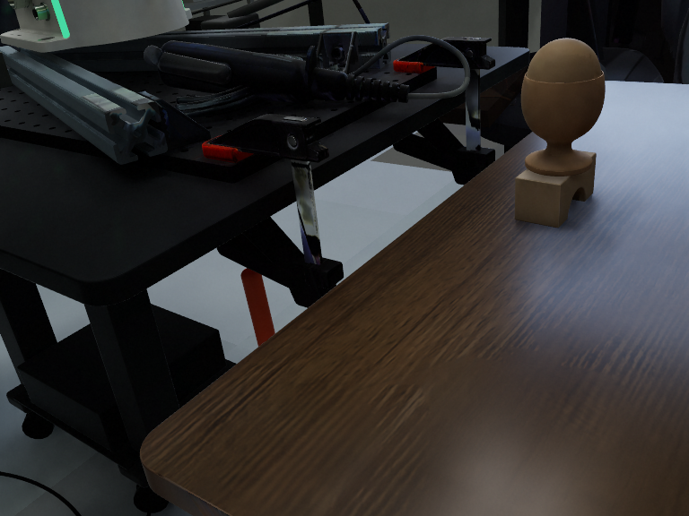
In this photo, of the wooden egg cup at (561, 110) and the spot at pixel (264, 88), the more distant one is the spot at pixel (264, 88).
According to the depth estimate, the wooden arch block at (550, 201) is 40.2 cm from the camera.
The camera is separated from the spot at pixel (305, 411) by 28.1 cm.
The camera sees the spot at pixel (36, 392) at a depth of 122.5 cm.
